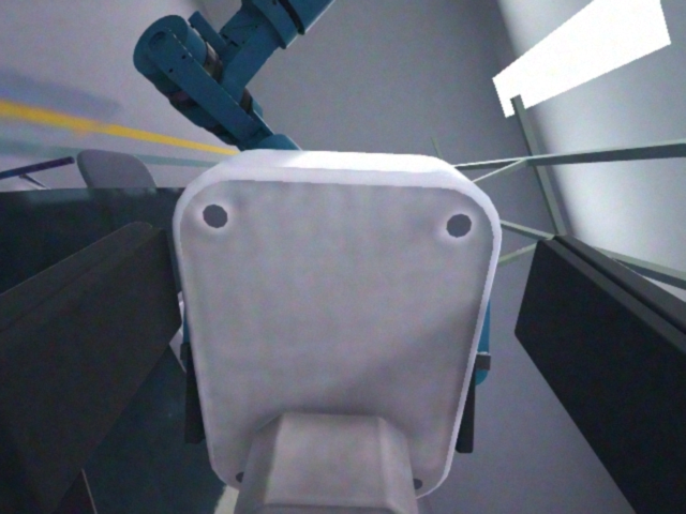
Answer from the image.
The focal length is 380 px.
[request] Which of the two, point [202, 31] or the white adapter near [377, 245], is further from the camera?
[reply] point [202, 31]
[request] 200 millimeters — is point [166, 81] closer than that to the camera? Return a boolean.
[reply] false
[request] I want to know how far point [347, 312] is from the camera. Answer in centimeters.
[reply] about 7.3 centimeters
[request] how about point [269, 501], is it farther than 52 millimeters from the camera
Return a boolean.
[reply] true
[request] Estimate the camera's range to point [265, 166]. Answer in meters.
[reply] about 0.064 meters
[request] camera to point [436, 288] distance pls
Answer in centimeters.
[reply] about 7.1 centimeters
